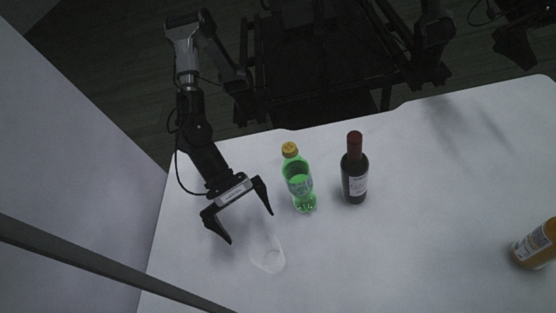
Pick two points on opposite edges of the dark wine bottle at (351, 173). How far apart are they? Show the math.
True size ≈ 5.7 cm
Opposite edges: (341, 173), (368, 173)
Size in pixels = 368 - 341 = 27 px
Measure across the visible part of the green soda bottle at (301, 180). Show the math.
True size ≈ 5.8 cm
Opposite edges: (286, 185), (311, 178)
Size in pixels = sqrt((311 - 286)^2 + (185 - 178)^2) = 26 px
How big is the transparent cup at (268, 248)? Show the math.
True size ≈ 7.2 cm
Opposite edges: (260, 267), (275, 236)
Size in pixels = sqrt((275 - 260)^2 + (267 - 236)^2) = 34 px
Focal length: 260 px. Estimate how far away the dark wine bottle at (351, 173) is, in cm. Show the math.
Distance from the camera = focal length * true size / size in pixels = 260 * 5.7 / 27 = 54.9 cm
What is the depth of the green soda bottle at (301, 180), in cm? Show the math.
Distance from the camera = focal length * true size / size in pixels = 260 * 5.8 / 26 = 58.0 cm
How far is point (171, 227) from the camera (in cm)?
75.4
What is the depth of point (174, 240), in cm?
72.7
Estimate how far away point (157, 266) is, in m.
0.693
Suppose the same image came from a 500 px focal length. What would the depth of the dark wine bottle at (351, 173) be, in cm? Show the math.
Distance from the camera = focal length * true size / size in pixels = 500 * 5.7 / 27 = 105.6 cm
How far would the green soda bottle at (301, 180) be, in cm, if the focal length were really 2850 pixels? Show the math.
Distance from the camera = focal length * true size / size in pixels = 2850 * 5.8 / 26 = 635.8 cm
